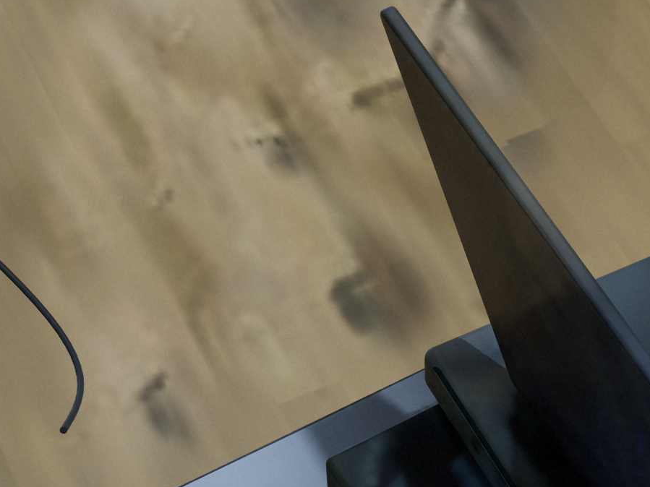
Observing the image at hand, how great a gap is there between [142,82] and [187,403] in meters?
0.439

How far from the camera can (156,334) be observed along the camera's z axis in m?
2.292

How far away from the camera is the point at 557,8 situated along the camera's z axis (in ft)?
8.407

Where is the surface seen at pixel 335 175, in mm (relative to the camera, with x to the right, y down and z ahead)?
(11, -72, 2417)

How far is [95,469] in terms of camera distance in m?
2.192

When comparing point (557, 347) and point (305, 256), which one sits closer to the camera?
point (557, 347)

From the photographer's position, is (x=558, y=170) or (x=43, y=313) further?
(x=558, y=170)

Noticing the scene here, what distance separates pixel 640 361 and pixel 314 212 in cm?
155.9

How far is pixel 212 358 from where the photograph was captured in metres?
2.270

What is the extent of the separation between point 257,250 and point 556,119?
1.189ft

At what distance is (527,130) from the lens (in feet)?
8.031

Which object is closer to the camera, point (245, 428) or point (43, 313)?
point (43, 313)

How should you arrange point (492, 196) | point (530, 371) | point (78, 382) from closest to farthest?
point (492, 196) < point (530, 371) < point (78, 382)

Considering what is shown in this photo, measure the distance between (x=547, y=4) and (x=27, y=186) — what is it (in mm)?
620

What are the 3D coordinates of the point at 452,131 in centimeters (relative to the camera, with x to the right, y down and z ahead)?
(5.2, -4.6, 93.5)

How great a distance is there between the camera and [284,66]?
8.270 feet

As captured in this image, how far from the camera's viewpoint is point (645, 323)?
3.690 ft

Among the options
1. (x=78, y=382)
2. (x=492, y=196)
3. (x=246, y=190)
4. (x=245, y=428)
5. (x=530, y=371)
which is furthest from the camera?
(x=246, y=190)

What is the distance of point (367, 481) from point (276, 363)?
1.160 m

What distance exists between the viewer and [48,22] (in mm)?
2577

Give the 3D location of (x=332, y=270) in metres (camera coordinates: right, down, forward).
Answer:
(0.008, 0.028, 2.336)

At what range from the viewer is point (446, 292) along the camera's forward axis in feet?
7.585

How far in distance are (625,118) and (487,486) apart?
139.7cm
